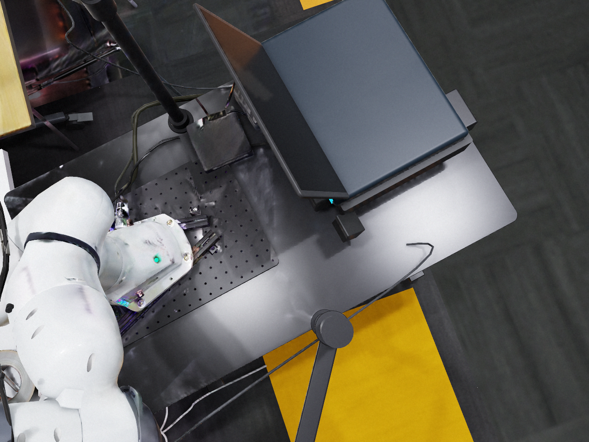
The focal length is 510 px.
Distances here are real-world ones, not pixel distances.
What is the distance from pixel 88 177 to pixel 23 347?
70.4 cm

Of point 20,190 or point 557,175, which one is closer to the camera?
point 20,190

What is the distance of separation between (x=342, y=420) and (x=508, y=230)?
0.935 m

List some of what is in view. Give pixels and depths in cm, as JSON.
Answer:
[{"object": "laptop", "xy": [322, 71], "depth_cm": 102.0}]

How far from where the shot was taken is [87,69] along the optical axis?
210.5cm

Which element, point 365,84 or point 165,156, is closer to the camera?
point 365,84

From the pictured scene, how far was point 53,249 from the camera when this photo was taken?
0.647 meters

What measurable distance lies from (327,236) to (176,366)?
1.405 feet

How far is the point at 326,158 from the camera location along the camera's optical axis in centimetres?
97.4

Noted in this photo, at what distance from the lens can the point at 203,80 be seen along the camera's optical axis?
2077 mm

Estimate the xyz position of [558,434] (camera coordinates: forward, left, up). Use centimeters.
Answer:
(178.1, -92.7, -74.8)

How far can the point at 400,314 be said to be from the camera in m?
1.876

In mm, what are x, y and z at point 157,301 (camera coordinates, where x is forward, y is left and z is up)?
(1103, 298, -175)

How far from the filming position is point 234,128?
3.774ft

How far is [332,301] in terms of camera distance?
1.099 meters

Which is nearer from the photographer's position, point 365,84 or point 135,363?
point 365,84

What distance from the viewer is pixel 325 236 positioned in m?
1.126

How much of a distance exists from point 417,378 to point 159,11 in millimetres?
1796
